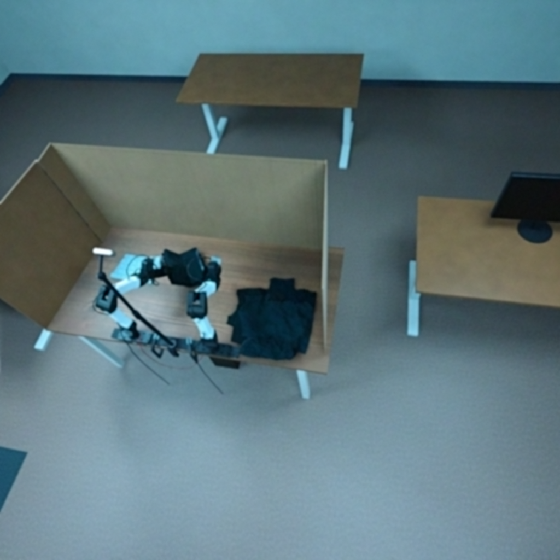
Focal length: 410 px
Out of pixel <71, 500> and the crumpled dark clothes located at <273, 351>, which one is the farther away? It would be pixel <71, 500>.
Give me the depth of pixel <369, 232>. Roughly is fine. Pixel <369, 232> sits about 3.6 metres away.
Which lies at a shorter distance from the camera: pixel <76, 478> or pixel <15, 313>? Looks like pixel <76, 478>.
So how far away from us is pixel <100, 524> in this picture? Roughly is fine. It's about 2.6 metres away.
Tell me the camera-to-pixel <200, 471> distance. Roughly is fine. 2.7 metres.
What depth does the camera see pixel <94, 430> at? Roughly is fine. 2.9 metres or so.
